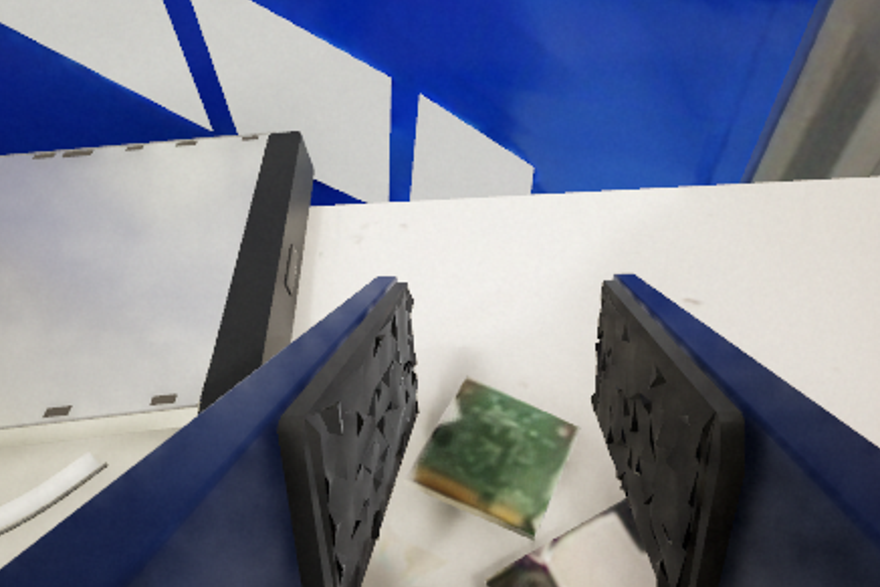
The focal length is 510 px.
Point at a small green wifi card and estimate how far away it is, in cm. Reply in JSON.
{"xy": [479, 428], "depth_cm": 10.8}
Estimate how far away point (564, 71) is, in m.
0.170
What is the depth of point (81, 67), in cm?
16.2
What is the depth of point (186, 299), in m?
0.119
